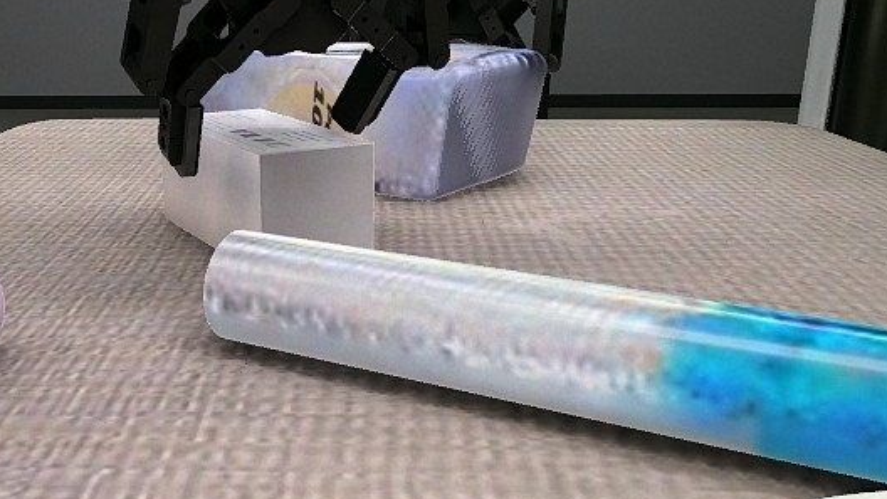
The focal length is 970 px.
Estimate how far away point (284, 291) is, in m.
0.341
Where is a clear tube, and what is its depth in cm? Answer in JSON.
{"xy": [825, 407], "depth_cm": 25.9}
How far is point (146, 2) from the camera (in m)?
0.394
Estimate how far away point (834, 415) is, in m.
0.259
